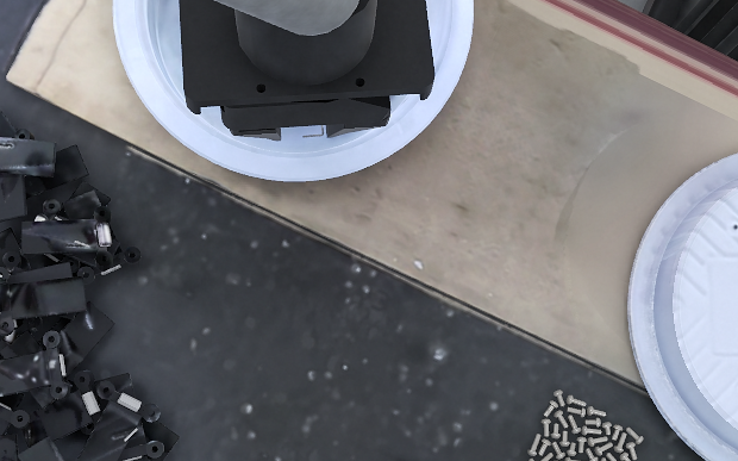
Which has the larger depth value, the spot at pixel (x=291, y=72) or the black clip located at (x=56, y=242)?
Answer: The black clip located at (x=56, y=242), by depth.
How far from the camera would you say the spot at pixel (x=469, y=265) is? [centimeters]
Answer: Estimated at 63.4 cm.
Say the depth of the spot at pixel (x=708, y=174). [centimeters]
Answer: I'd say 64.7 cm.
